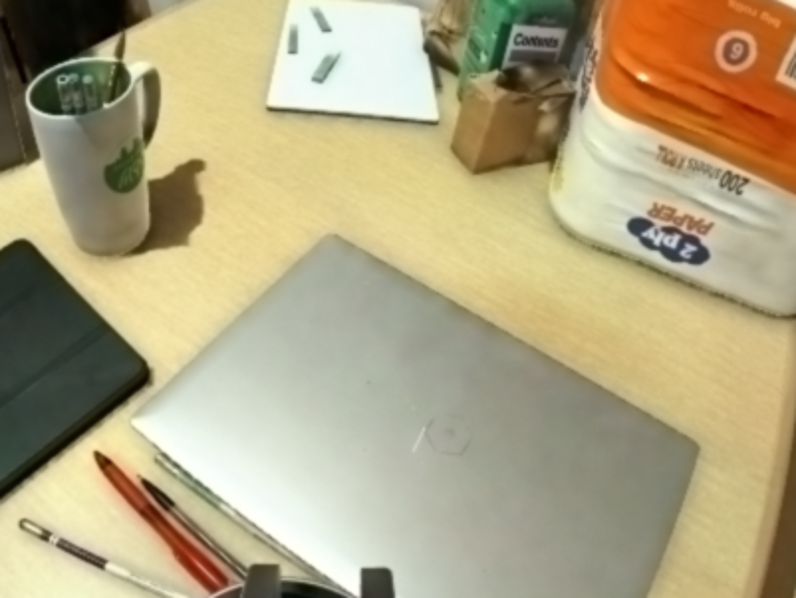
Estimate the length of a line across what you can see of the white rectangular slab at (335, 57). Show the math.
Physical size ~ 19.6 cm
Edges: (278, 53), (436, 66)
Size in pixels = sqrt((436 - 278)**2 + (66 - 53)**2) = 159 px
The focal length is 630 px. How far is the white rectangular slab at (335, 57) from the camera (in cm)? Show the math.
Distance from the camera = focal length * physical size / size in pixels = 630 * 19.6 / 159 = 77.7 cm
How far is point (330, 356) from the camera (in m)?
0.438
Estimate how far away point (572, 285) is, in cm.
52.9
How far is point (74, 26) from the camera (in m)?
0.860
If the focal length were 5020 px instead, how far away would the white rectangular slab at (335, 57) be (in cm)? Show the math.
Distance from the camera = focal length * physical size / size in pixels = 5020 * 19.6 / 159 = 618.8 cm
